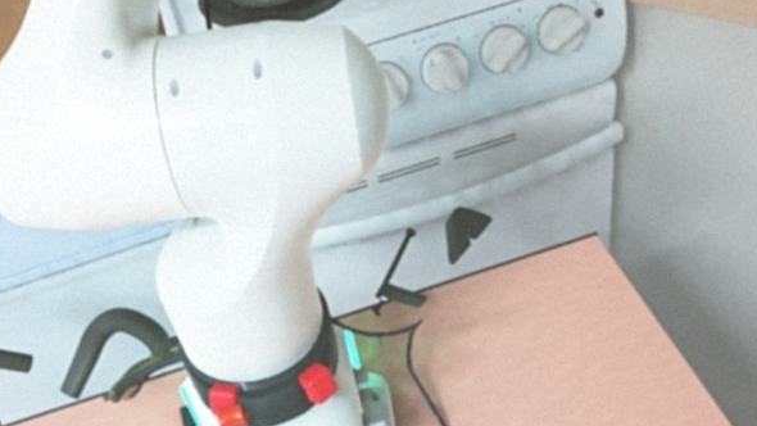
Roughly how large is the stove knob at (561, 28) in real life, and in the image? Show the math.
True size ≈ 5.3 cm
Edge pixels: (544, 47), (578, 12)
Size in pixels = √((578 - 544)² + (47 - 12)²) = 49 px
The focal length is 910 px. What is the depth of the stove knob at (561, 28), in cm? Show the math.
Distance = focal length × true size / size in pixels = 910 × 5.3 / 49 = 98.4 cm
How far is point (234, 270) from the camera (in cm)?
58.4
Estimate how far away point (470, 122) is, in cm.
112.6
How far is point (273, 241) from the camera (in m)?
0.562
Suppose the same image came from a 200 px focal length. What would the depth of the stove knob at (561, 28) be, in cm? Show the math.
Distance = focal length × true size / size in pixels = 200 × 5.3 / 49 = 21.6 cm
